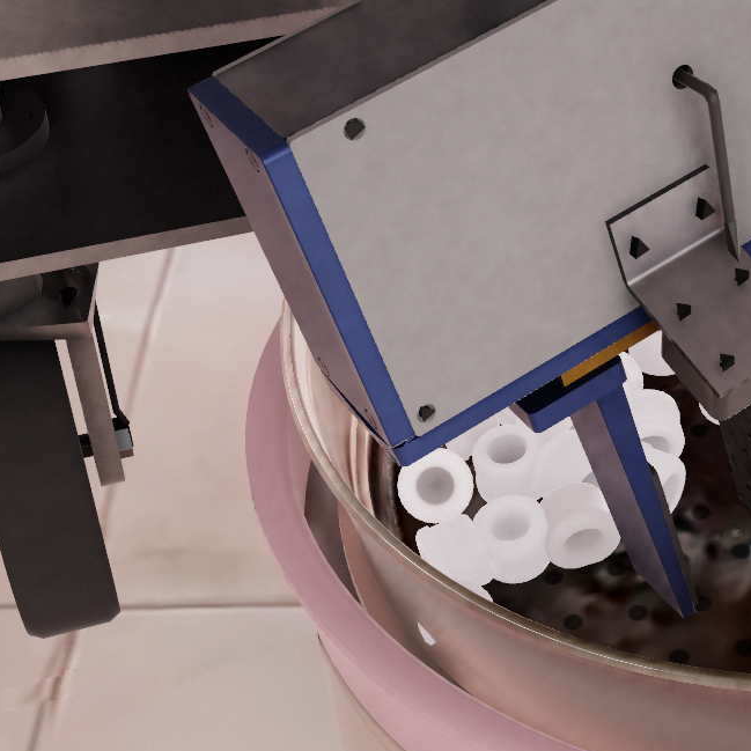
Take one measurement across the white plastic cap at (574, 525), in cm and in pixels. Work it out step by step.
Actual size ≈ 2.6 cm
Opposite edges: (559, 487), (590, 563)
Size in pixels = sqrt((590 - 559)^2 + (563 - 487)^2) = 82 px
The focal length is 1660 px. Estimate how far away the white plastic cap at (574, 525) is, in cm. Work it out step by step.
Depth = focal length * actual size / size in pixels = 1660 * 2.6 / 82 = 52.6 cm
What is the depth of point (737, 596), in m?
0.498
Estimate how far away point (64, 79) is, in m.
0.754
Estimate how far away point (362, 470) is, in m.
0.540
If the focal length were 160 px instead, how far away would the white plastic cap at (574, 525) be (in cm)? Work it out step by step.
Depth = focal length * actual size / size in pixels = 160 * 2.6 / 82 = 5.1 cm
